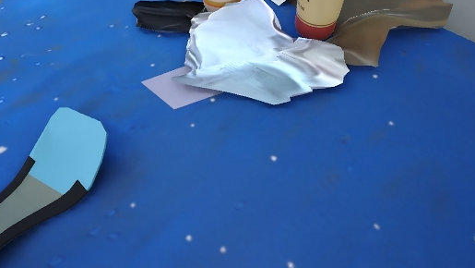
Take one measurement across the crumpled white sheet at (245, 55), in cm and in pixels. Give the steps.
Physical size: about 23.9 cm
Edge pixels: (144, 85), (305, 38)
Size in pixels = sqrt((305 - 144)^2 + (85 - 38)^2) = 168 px
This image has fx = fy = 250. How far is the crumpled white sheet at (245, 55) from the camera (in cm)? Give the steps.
Distance = focal length * physical size / size in pixels = 250 * 23.9 / 168 = 35.6 cm
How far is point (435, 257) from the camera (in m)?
0.259
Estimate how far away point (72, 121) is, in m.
0.270
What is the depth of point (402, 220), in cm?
27.6
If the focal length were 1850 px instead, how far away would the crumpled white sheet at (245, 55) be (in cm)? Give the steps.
Distance = focal length * physical size / size in pixels = 1850 * 23.9 / 168 = 263.2 cm
